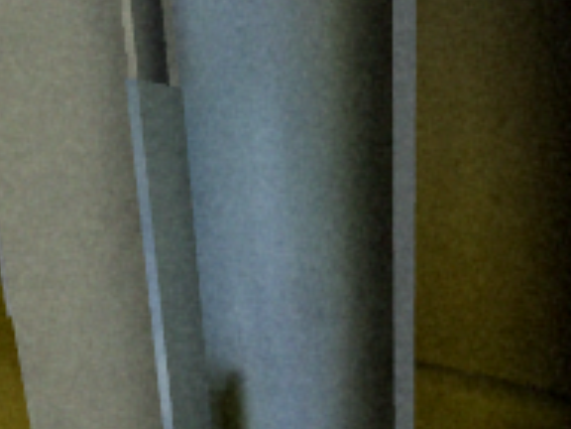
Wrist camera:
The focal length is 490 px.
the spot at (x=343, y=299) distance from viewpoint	8 cm
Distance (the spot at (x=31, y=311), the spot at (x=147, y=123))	4 cm
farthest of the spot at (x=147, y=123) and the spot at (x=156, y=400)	the spot at (x=156, y=400)
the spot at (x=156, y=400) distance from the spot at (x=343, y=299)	4 cm
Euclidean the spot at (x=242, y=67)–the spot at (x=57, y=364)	6 cm
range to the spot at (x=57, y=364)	9 cm
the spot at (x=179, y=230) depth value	8 cm
